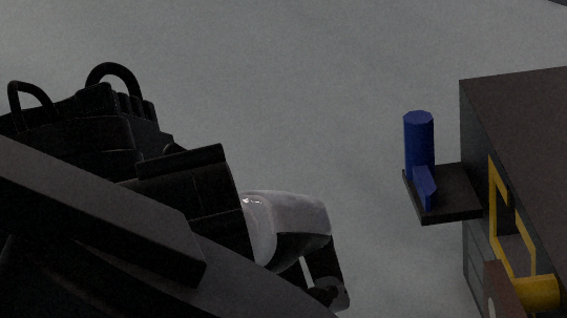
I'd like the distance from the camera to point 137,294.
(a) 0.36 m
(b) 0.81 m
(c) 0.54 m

a

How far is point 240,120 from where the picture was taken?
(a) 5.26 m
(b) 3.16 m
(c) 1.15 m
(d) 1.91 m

c

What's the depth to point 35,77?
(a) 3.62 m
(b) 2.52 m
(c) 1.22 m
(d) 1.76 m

c

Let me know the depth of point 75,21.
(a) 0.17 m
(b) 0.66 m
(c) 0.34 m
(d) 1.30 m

d

